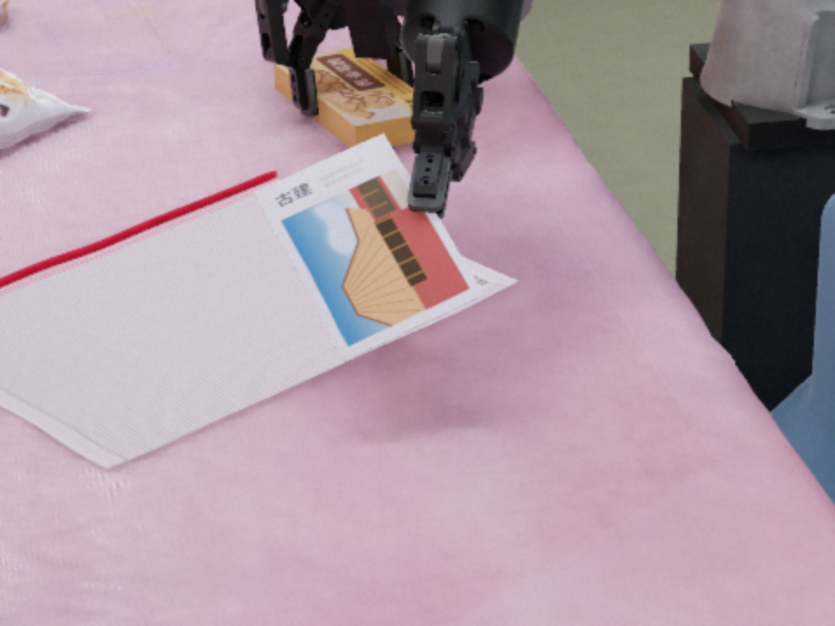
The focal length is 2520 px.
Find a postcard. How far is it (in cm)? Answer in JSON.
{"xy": [345, 210], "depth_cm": 156.6}
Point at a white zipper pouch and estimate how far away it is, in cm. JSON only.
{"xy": [58, 327], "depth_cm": 163.9}
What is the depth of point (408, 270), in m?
1.537
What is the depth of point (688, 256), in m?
2.080
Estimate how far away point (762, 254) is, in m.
1.975
